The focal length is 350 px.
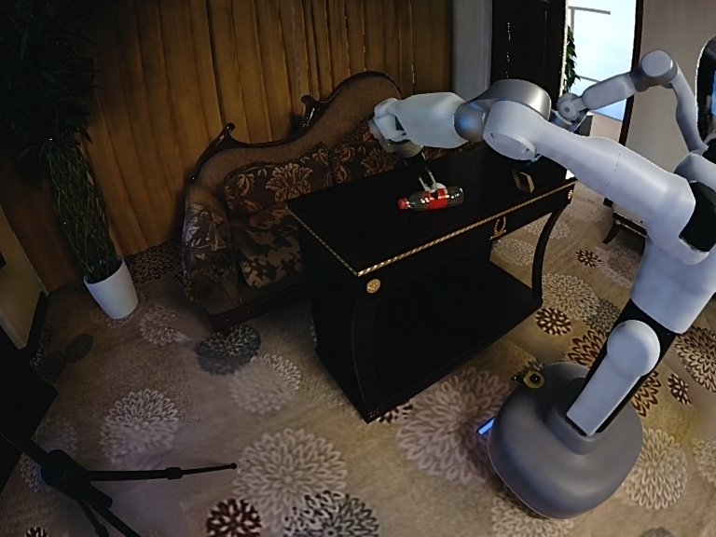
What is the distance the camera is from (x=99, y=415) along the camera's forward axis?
1.322 m

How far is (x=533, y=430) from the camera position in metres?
0.974

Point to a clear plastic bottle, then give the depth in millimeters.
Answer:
(424, 203), 1017 millimeters

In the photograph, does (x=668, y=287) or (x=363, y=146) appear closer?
(x=668, y=287)

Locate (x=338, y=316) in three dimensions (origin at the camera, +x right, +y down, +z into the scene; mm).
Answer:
(-87, 217, 1576)

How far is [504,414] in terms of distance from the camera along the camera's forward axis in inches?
41.77

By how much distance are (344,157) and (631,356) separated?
6.337ft

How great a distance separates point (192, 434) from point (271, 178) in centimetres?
144.8

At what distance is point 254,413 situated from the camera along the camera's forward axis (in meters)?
1.395

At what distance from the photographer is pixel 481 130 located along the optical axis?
0.522 meters

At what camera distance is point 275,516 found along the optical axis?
1.024m

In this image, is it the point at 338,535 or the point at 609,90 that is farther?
the point at 338,535

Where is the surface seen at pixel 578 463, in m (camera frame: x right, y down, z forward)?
(0.703, 0.623, 0.842)

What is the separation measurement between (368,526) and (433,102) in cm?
127.6

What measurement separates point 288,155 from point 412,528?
2180 mm

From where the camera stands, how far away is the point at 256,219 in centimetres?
193.1

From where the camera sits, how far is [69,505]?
2.989 ft
